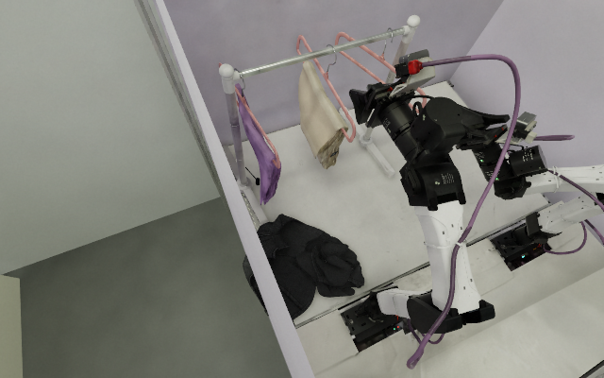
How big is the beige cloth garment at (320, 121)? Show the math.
True size ≈ 26.7 cm
Edge pixels: (299, 77), (337, 155)
Apparent size = sqrt((337 - 299)^2 + (155 - 77)^2) = 87 px
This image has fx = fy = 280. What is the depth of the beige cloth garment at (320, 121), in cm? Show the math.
Distance from the camera = focal length * true size / apparent size = 280 * 26.7 / 87 = 85.9 cm
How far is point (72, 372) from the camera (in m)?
1.381
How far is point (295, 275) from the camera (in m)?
0.921
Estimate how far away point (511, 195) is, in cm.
70.2
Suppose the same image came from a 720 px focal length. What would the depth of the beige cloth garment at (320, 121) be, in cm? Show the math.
Distance from the camera = focal length * true size / apparent size = 720 * 26.7 / 87 = 221.0 cm
